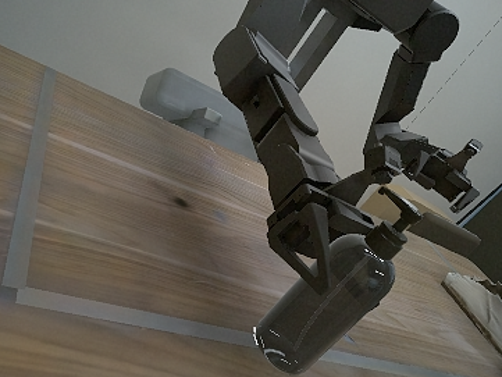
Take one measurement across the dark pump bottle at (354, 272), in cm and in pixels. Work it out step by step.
Physical size ~ 19.9 cm
Endpoints: (271, 364), (415, 206)
Size in pixels = sqrt((415 - 271)**2 + (364 - 206)**2) = 214 px
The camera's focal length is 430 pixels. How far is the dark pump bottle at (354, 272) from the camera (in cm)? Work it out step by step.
Depth = focal length * physical size / size in pixels = 430 * 19.9 / 214 = 40.0 cm
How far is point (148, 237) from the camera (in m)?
0.498
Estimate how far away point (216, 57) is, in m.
0.756
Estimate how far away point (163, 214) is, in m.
0.553
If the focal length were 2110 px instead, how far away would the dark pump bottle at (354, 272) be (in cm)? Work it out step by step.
Depth = focal length * physical size / size in pixels = 2110 * 19.9 / 214 = 196.2 cm
